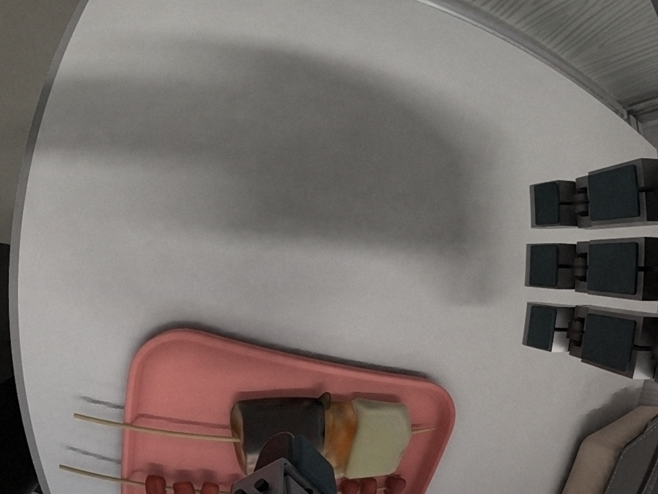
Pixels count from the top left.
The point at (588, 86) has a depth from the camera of 11 inches.
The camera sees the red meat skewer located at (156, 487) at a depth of 6 inches.
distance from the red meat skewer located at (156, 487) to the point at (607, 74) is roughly 25 inches
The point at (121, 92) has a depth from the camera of 7 inches.
